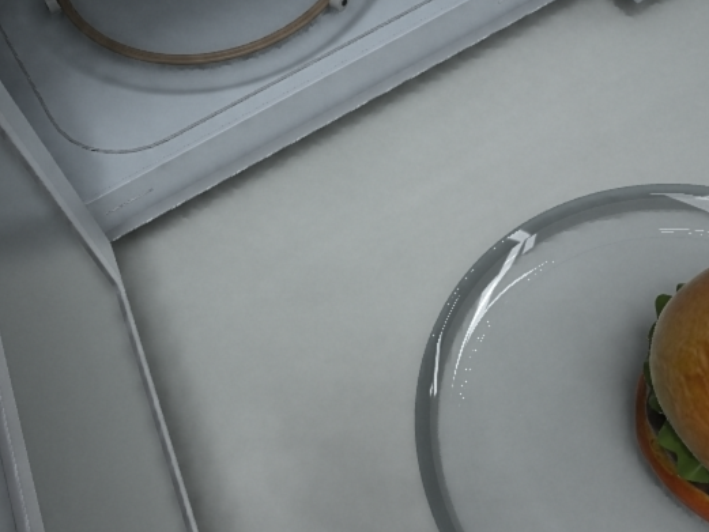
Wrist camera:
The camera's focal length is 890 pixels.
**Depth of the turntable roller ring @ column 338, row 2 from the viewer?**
18.9 in

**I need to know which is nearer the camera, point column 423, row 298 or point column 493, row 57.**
point column 423, row 298

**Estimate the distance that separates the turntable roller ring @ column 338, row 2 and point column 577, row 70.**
5.5 in

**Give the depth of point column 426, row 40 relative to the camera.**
18.9 in

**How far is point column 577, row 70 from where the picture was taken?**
20.0 in

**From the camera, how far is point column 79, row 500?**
9.0 in

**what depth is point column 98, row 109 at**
18.1 in

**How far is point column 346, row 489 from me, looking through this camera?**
16.0 in

